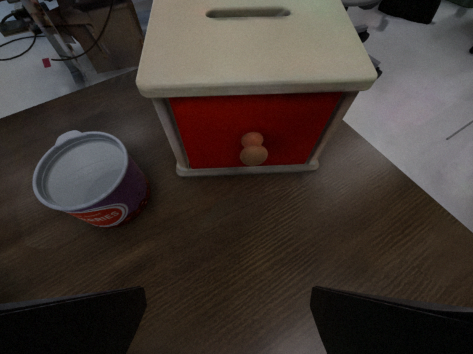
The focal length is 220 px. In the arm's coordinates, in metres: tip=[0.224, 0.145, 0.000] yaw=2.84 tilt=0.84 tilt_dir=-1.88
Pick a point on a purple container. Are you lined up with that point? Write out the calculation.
Purple container: pixel (125, 200)
Spot straight below the gripper: (230, 295)
Offset right in the picture ≈ -0.083 m
Offset up in the picture ≈ 0.066 m
Picture right, in the arm's axes = (cos(yaw), sin(yaw)) = (cos(2.84), sin(2.84)) = (-0.955, 0.297)
Picture up, in the arm's axes = (-sin(yaw), cos(yaw)) = (-0.297, -0.955)
Move = offset right × picture right + offset up × picture up = -0.083 × (-0.955, 0.297) + 0.066 × (-0.297, -0.955) = (0.060, -0.088) m
Target = tip + move = (0.224, 0.145) + (0.060, -0.088) = (0.284, 0.057) m
Length of the move = √(0.060² + (-0.088)²) = 0.107 m
Lined up (within 0.02 m)? 0.107 ≥ 0.02, so no
